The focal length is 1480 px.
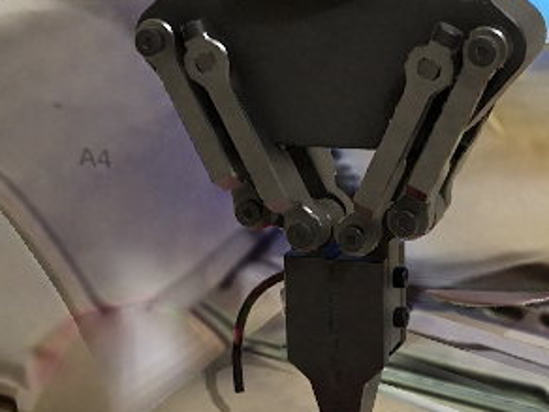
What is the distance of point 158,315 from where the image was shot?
58.2cm

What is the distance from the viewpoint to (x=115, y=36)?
625mm

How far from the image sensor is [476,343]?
56.5 centimetres

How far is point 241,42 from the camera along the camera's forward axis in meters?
0.34

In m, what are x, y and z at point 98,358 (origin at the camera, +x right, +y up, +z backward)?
(-0.064, -0.055, -0.553)

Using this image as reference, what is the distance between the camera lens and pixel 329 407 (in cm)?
35.9

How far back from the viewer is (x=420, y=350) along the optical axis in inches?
22.56

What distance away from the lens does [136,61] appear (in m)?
0.62

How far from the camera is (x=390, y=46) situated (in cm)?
32.7

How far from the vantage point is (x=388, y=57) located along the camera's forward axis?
0.33 metres
